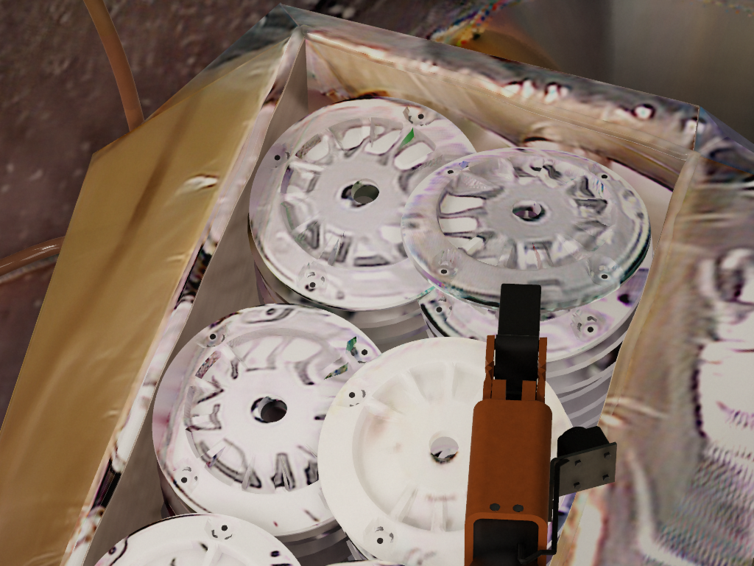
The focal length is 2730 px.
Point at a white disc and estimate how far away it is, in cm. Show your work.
Pixel: (533, 230)
Endpoints: (400, 230), (650, 230)
Apparent span = 650 - 400 = 250 px
True span ≈ 14.0 cm
Distance from the camera = focal length × true span / apparent span = 2730 × 14.0 / 250 = 152.9 cm
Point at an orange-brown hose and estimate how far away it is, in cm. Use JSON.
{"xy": [98, 8], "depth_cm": 158.2}
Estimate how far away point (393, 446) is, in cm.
149.1
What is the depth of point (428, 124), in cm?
160.4
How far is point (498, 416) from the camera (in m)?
1.36
